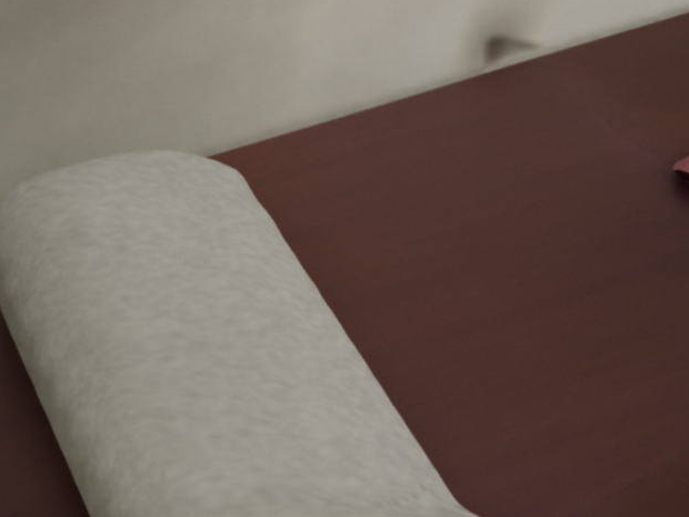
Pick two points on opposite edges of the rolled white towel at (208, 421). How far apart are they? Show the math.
Real span ≈ 12.5 cm
Edge pixels: (87, 510), (340, 325)
Span in the image = √((340 − 87)² + (510 − 325)²) = 313 px
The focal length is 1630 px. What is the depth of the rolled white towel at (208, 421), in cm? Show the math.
Distance from the camera = focal length × real span / span in the image = 1630 × 12.5 / 313 = 65.1 cm
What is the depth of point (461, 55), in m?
0.970
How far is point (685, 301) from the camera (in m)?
0.778
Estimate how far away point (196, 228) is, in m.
0.699
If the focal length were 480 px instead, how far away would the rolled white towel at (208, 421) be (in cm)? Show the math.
Distance from the camera = focal length × real span / span in the image = 480 × 12.5 / 313 = 19.2 cm
